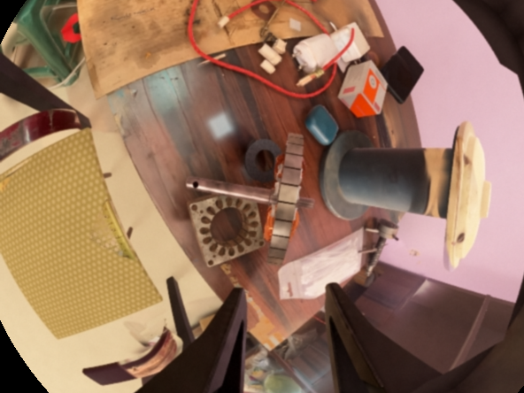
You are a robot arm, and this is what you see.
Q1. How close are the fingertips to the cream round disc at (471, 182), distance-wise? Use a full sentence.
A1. From the fingertips, the distance to the cream round disc comes to 18.3 centimeters.

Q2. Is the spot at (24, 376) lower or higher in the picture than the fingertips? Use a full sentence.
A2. The spot at (24, 376) is lower in the picture.

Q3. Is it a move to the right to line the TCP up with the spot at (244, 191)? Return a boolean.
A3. False

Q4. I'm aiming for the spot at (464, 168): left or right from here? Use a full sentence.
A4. The spot at (464, 168) lies to the gripper's right.

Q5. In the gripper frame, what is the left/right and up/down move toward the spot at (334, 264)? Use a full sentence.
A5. To center the spot at (334, 264) on the tool axis, the gripper moves 8.9 centimeters to the right and 17.9 centimeters down.

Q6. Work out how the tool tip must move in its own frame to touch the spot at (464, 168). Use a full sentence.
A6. Using the gripper's own axes, the move from the fingertips to the spot at (464, 168) is 16.7 centimeters to the right, 3.5 centimeters up and 7.3 centimeters forward.

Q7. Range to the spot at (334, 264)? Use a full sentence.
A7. The image puts the spot at (334, 264) at a depth of 33.7 centimeters.

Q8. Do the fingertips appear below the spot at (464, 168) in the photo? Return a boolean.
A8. True.

